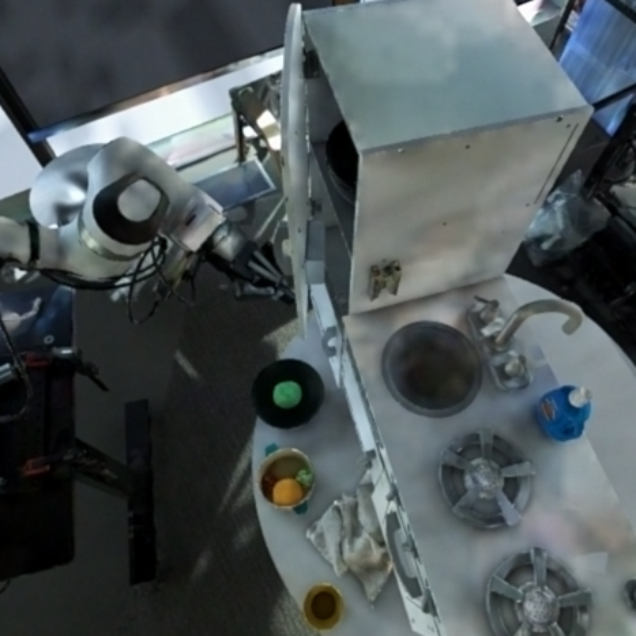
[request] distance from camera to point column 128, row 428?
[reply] 75.8 in
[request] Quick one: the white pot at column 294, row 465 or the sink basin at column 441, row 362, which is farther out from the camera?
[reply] the white pot
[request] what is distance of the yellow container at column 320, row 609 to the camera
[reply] 43.2 in
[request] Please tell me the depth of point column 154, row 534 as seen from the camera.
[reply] 69.9 in
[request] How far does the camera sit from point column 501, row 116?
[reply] 22.8 in
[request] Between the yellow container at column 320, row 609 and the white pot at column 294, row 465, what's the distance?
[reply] 11.4 in
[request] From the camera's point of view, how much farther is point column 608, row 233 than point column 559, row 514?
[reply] 55.2 in
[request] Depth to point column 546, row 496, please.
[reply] 29.8 in
